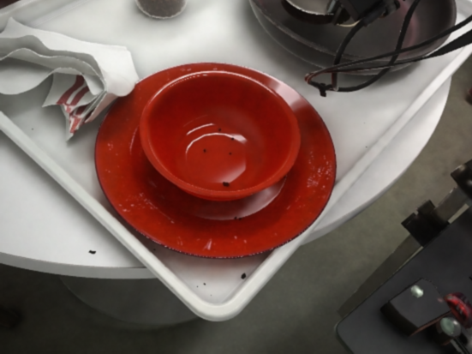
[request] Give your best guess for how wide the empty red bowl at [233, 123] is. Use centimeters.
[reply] approximately 16.2 centimeters
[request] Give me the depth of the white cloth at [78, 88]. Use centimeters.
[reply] approximately 57.6 centimeters
